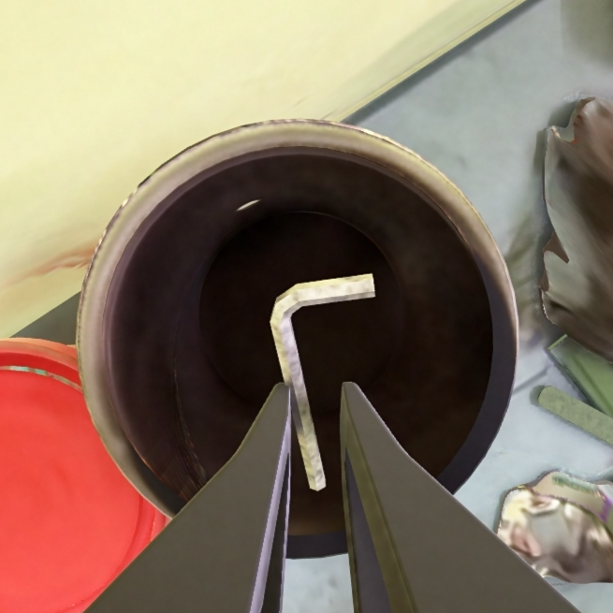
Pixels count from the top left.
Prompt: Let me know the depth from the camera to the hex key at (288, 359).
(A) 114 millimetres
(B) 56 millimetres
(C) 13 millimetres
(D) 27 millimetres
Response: A

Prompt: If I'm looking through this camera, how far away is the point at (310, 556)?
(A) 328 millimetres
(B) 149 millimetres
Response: B

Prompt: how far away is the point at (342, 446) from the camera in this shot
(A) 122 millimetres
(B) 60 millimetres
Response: A

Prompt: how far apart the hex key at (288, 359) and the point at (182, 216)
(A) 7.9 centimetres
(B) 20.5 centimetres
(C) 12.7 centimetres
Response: A

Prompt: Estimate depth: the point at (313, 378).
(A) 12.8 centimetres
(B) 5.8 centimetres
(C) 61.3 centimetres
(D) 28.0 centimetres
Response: D

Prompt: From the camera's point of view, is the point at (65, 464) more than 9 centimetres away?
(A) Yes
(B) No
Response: A

